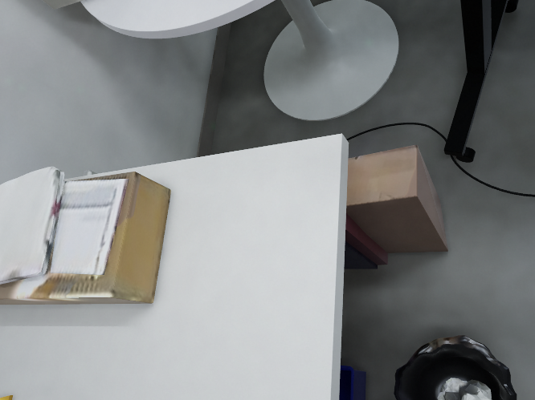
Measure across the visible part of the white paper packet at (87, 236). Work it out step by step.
Physical size ≈ 14.1 cm
Edges: (82, 274), (96, 180)
Size in the image = sqrt((96 - 82)^2 + (274 - 180)^2) = 95 px
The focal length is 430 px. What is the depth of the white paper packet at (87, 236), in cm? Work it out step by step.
Depth = focal length * physical size / size in the image = 430 * 14.1 / 95 = 63.8 cm
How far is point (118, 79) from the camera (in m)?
1.30
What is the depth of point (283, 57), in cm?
169.7
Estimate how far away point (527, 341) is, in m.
1.09
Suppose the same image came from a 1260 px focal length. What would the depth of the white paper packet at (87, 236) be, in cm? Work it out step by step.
Depth = focal length * physical size / size in the image = 1260 * 14.1 / 95 = 187.0 cm
